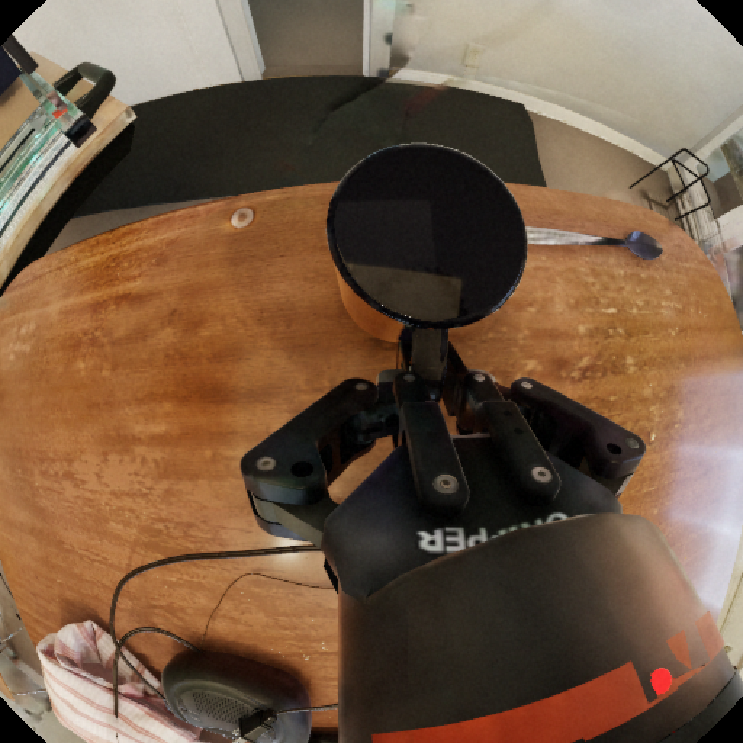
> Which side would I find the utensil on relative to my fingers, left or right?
right
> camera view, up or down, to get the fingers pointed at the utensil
up
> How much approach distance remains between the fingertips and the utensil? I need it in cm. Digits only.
11.2
